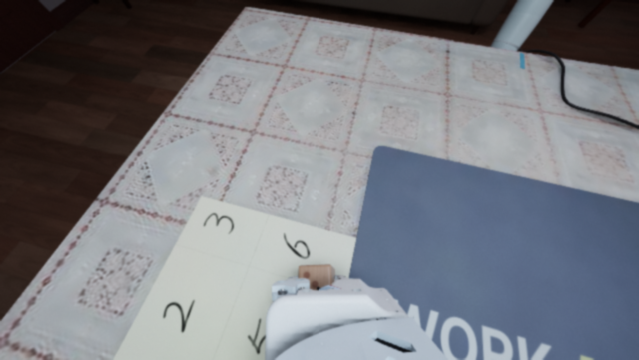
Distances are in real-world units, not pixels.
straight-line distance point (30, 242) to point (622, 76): 1.974 m
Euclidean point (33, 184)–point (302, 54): 1.629 m
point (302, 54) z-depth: 0.368 m
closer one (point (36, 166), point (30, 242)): Point (30, 242)
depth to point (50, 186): 1.076 m
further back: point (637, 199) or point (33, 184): Point (33, 184)
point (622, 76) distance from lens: 0.345 m
